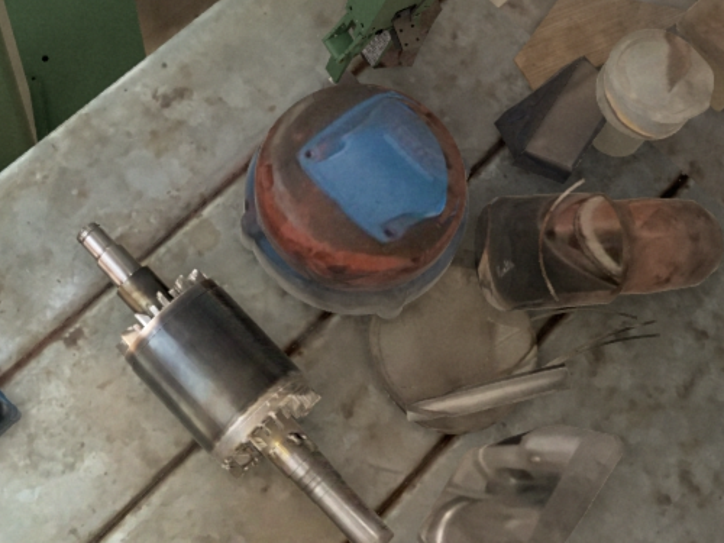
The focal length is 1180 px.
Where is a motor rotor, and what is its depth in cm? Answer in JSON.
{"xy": [236, 365], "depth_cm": 117.3}
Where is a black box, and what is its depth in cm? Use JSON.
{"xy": [562, 139], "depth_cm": 140.6}
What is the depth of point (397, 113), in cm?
132.7
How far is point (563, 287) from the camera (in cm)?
128.7
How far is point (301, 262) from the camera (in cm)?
126.1
